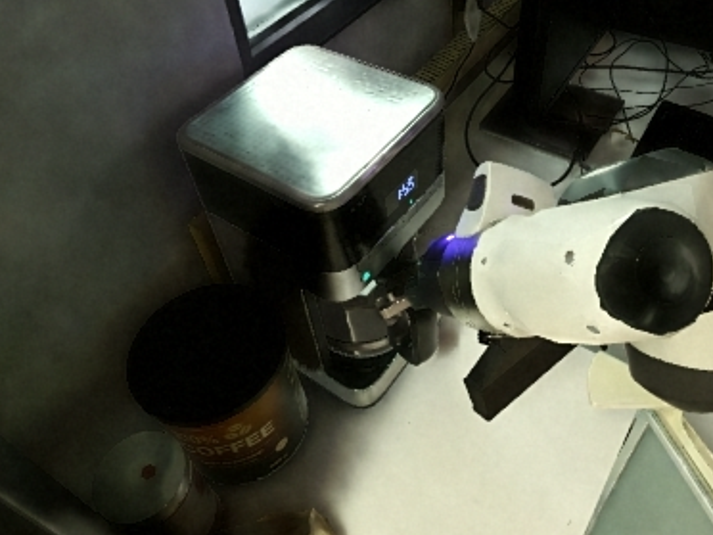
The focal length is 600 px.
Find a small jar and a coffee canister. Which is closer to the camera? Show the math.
Small jar: pixel (161, 509), depth ≈ 54.9 cm
Coffee canister: pixel (215, 340), depth ≈ 63.8 cm
Depths: 54.9 < 63.8
Closer to the camera: small jar
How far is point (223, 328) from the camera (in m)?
0.648
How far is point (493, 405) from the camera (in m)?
0.478
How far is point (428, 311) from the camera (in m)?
0.630
